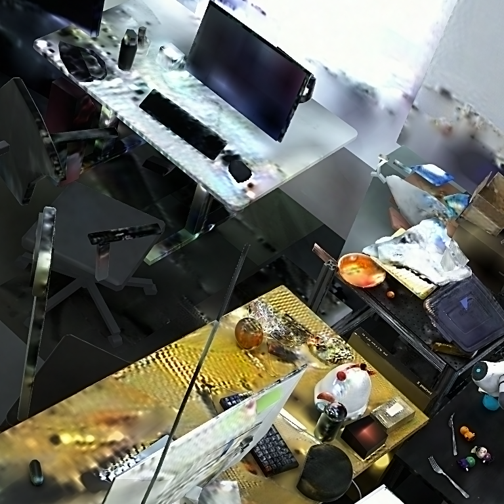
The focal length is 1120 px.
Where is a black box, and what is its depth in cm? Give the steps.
Position in the image: (363, 428)
Endpoints: (351, 422), (376, 449)
Span in pixels = sqrt((376 - 351)^2 + (449 - 422)^2) = 37 px
Real span ≈ 12.3 cm
Depth = focal length * real span / span in pixels = 1120 * 12.3 / 37 = 372.3 cm
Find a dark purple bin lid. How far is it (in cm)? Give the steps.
Position in the image: (457, 328)
Endpoints: (443, 285), (487, 343)
Span in pixels = sqrt((487 - 443)^2 + (343 - 285)^2) = 73 px
Real span ≈ 27.6 cm
Depth = focal length * real span / span in pixels = 1120 * 27.6 / 73 = 423.5 cm
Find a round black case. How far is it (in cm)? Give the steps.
Position in the image: (329, 472)
Endpoints: (302, 465), (351, 482)
Span in pixels = sqrt((351 - 302)^2 + (482 - 465)^2) = 52 px
Real span ≈ 16.6 cm
Depth = focal length * real span / span in pixels = 1120 * 16.6 / 52 = 357.5 cm
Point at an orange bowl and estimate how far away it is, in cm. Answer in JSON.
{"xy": [351, 267], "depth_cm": 435.7}
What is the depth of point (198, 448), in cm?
312.4
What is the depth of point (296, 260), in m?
5.538
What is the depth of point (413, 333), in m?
4.202
